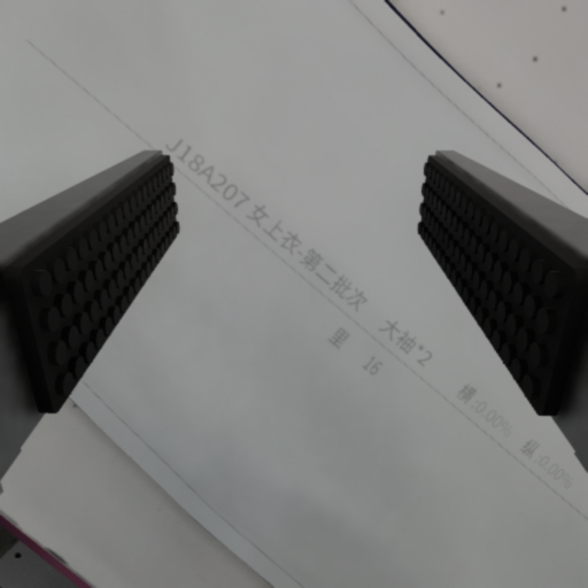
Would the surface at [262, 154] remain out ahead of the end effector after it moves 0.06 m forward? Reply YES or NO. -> YES
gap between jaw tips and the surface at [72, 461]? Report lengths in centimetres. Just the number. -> 19.1
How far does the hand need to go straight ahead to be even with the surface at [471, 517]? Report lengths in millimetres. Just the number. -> 61
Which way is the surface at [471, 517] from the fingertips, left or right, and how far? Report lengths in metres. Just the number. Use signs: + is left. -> -0.088
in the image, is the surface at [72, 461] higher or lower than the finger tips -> lower
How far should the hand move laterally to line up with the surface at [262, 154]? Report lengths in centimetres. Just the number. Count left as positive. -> 1.6
